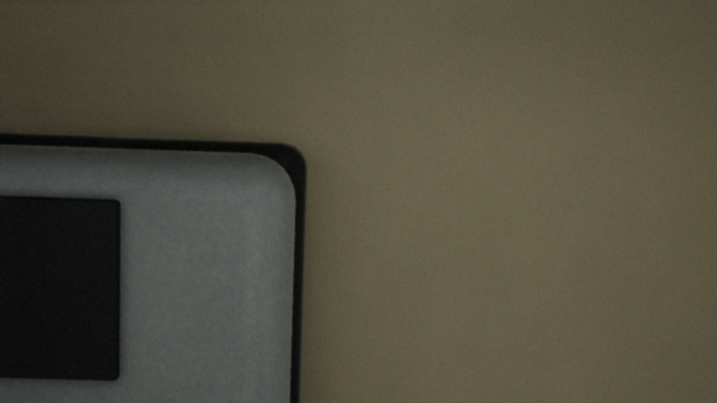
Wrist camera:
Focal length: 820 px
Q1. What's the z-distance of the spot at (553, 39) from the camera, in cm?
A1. 84.8

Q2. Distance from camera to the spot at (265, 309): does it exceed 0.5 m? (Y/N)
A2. Y

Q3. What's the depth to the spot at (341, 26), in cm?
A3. 84.1

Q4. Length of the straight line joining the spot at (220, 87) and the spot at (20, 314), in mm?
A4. 307

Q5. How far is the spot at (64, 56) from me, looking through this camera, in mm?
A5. 837

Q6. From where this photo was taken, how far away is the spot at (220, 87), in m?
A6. 0.845

